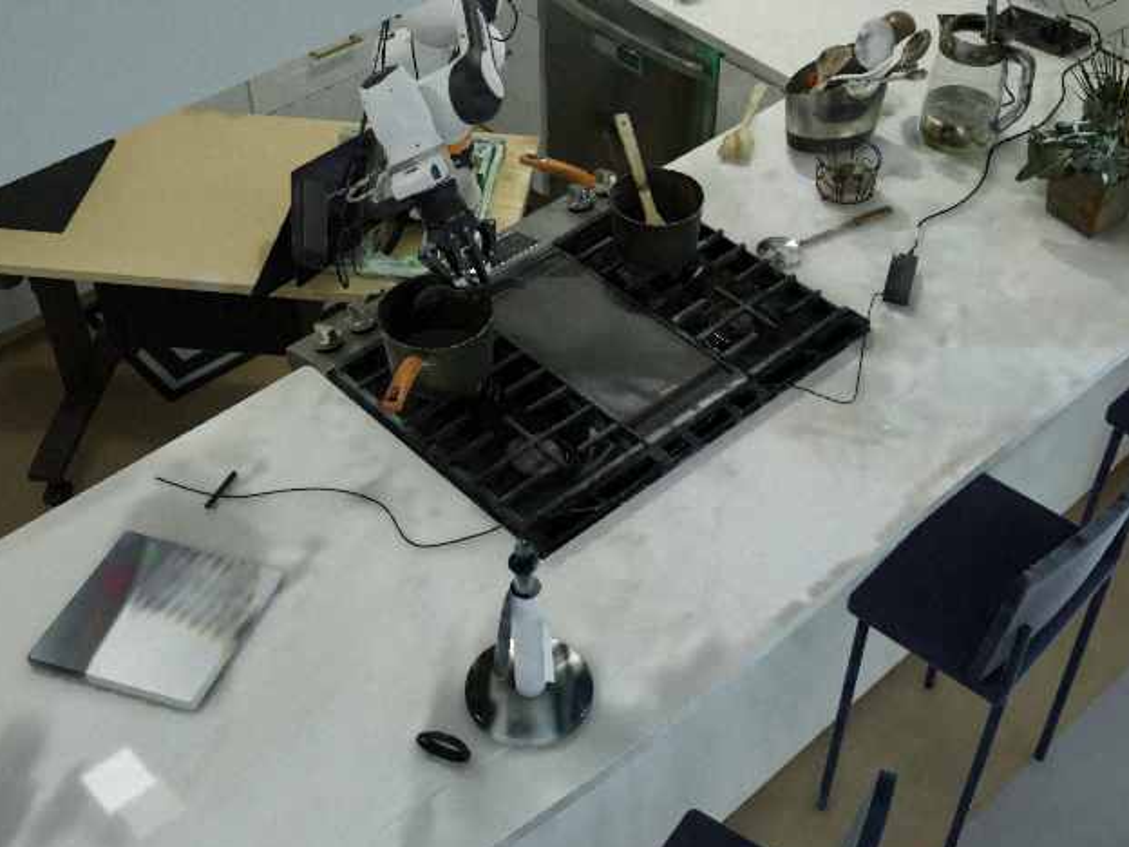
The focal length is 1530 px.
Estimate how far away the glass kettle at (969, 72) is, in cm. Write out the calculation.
Real size ≈ 19.6 cm
Edge pixels: (932, 66), (1032, 84)
Apparent size = √((1032 - 932)² + (84 - 66)²) = 102 px
Distance = focal length · real size / apparent size = 1530 · 19.6 / 102 = 294.0 cm
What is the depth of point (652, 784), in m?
2.652
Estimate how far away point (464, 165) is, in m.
3.076
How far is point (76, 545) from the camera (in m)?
2.311
